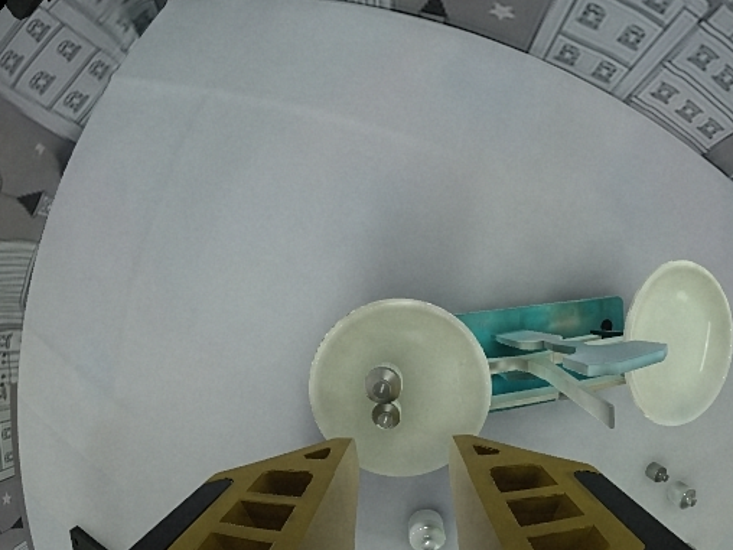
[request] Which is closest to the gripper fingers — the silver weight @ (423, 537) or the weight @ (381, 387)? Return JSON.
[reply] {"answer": "weight"}
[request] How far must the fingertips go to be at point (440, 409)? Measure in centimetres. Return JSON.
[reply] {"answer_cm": 5}
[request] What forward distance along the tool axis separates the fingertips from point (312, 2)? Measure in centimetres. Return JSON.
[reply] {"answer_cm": 25}
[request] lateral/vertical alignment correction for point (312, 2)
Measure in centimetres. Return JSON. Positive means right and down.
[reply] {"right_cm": -8, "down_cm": -23}
